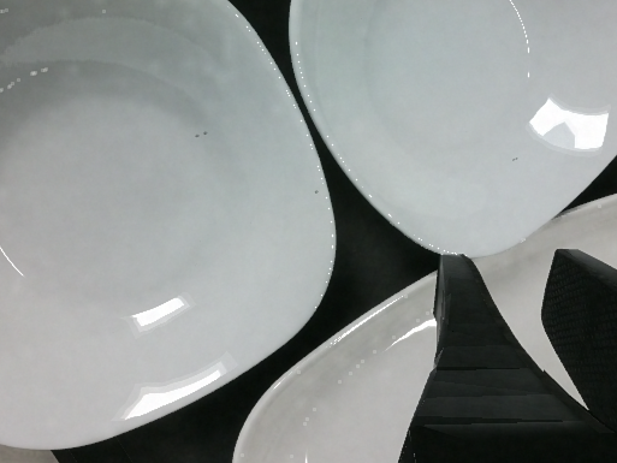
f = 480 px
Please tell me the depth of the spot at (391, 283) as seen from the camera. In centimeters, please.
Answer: About 19.2 cm.
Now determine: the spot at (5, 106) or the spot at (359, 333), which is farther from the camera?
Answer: The spot at (359, 333), I'd say.
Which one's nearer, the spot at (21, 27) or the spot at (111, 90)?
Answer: Should be the spot at (21, 27).
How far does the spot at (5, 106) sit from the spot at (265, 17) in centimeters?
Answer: ~8.3 cm
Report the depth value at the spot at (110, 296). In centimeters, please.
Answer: Roughly 16.3 cm.
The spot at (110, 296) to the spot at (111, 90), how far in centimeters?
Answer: It comes to 6.6 cm.
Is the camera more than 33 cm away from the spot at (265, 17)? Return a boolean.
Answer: false
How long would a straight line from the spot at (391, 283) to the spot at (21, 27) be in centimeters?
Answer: Best guess: 14.6 cm.
